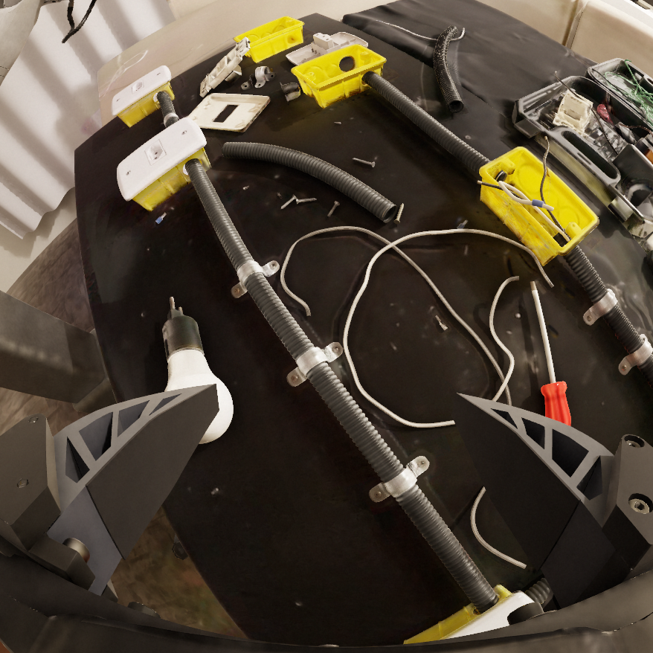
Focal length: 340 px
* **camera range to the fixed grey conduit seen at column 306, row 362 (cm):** 26.3
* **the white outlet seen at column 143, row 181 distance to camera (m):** 0.322
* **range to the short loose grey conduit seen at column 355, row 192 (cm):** 30.9
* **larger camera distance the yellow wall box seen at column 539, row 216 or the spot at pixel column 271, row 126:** spot at pixel column 271, row 126
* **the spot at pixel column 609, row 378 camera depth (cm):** 23.3
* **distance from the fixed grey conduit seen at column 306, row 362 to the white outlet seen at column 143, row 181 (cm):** 27.4
